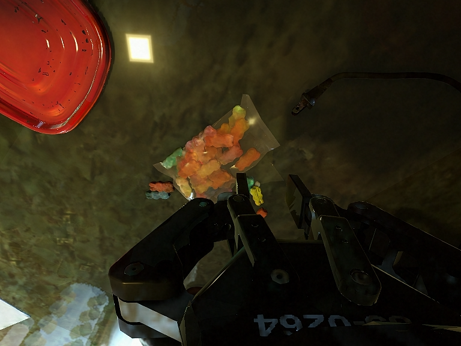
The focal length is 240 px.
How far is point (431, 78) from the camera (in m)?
0.222
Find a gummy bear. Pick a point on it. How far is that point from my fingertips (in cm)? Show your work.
Where the fingertips would meet: pixel (265, 185), depth ≈ 17.2 cm
Gummy bear: pixel (162, 195), depth ≈ 30.3 cm
Ahead = object depth - fingertip depth = 30.3 - 17.2 = 13.1 cm
Right of the fingertips ≈ -11.2 cm
Down from the fingertips ≈ 2.0 cm
Straight-line distance = √(ahead² + right² + down²) = √(13.1² + (-11.2)² + 2.0²) = 17.4 cm
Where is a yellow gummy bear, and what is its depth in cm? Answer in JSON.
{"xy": [256, 190], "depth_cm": 29.2}
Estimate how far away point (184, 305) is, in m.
0.076
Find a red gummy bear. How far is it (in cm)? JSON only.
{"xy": [157, 187], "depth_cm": 29.7}
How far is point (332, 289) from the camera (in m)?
0.075
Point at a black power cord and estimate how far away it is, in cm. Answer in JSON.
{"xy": [308, 99], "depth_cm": 22.3}
